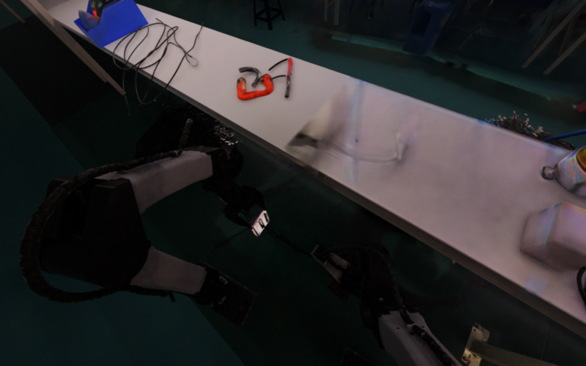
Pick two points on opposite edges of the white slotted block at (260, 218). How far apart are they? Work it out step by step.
True size ≈ 8.1 cm
Edges: (252, 231), (266, 211)
Size in pixels = √((266 − 252)² + (231 − 211)²) = 24 px
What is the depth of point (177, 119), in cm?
83.4
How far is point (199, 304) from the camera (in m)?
0.489
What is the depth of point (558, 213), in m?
0.265
